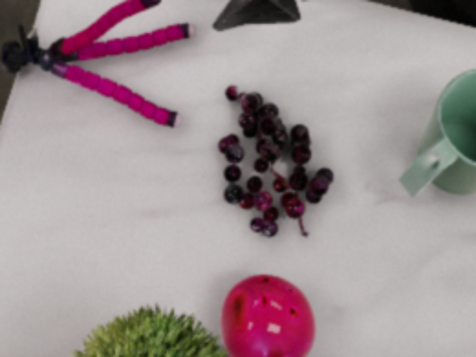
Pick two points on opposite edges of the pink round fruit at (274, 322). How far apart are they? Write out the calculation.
Actual span ≈ 7.4 cm
Edges: (221, 334), (314, 314)
Span in the image = √((314 − 221)² + (334 − 314)²) = 95 px
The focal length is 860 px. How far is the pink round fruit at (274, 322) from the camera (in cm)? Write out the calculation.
Depth = focal length × actual span / span in the image = 860 × 7.4 / 95 = 67.0 cm
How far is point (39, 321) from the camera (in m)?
0.715
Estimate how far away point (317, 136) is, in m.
0.797
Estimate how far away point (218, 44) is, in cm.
82.6
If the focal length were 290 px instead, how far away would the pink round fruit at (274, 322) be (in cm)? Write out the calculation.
Depth = focal length × actual span / span in the image = 290 × 7.4 / 95 = 22.6 cm
